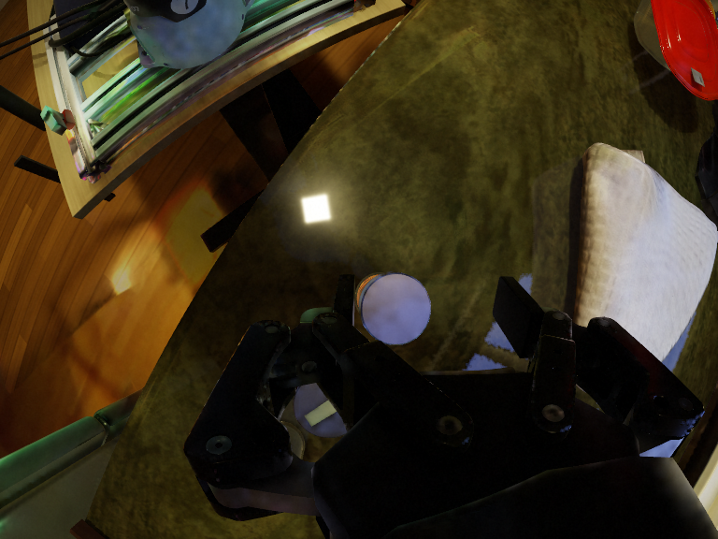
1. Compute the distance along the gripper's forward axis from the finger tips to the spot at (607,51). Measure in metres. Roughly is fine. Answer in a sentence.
The gripper's remaining advance to be level with the spot at (607,51) is 0.26 m.
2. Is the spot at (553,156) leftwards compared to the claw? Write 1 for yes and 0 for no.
0
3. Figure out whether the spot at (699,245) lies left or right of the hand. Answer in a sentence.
Relative to my fingers, the spot at (699,245) is on my right.
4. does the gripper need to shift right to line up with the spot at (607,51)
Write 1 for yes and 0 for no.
1
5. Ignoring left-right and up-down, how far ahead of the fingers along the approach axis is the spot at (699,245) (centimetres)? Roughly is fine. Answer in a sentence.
Depth-wise, along the approach, the spot at (699,245) lies in front of the fingers by 9 cm.
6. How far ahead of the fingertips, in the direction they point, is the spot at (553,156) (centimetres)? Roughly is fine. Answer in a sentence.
Along the tool axis, the spot at (553,156) sits beyond the tool tip by 18 cm.
